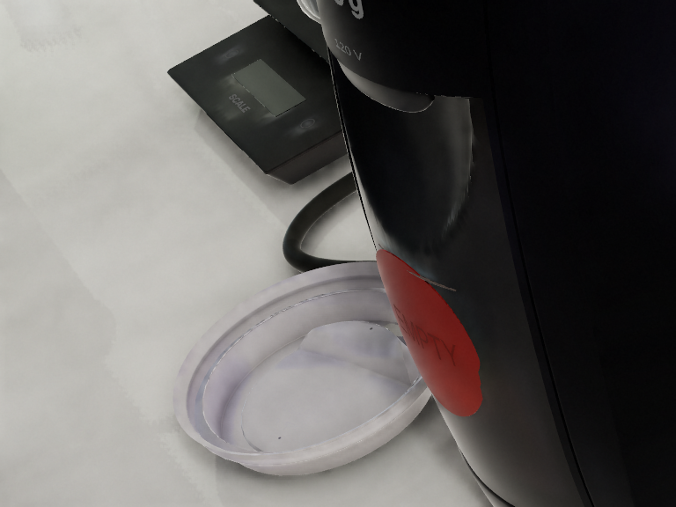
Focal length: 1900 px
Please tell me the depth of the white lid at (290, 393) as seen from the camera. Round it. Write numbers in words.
Twenty-five inches.
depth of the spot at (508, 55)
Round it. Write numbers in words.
Sixteen inches.
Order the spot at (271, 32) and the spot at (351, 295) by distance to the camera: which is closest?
The spot at (351, 295).
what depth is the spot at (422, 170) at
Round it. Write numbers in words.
Nineteen inches.
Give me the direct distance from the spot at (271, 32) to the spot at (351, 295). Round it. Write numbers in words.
Eight inches.
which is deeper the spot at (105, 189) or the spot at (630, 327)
The spot at (105, 189).
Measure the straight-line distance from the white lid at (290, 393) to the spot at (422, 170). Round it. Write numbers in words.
Seven inches.
